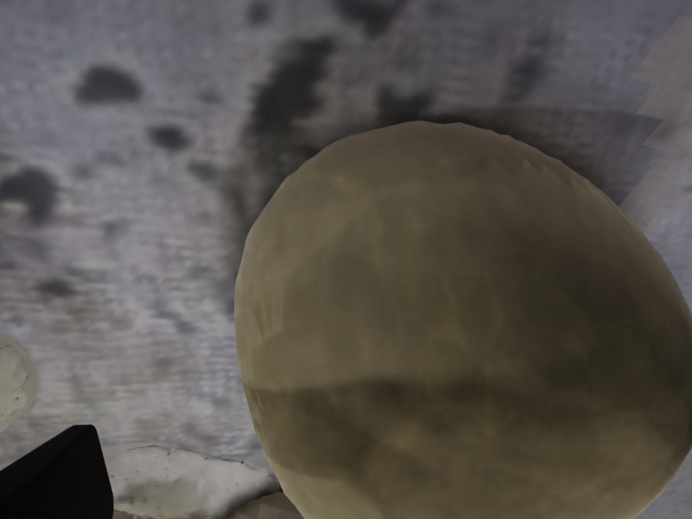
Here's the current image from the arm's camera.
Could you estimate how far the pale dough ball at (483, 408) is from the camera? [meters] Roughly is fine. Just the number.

0.09

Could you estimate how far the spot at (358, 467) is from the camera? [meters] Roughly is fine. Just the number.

0.10

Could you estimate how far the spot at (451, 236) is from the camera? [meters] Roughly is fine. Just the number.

0.09

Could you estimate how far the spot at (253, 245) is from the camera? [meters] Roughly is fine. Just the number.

0.11

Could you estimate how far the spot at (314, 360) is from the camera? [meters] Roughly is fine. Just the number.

0.10

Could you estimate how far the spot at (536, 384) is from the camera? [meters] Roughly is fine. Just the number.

0.09

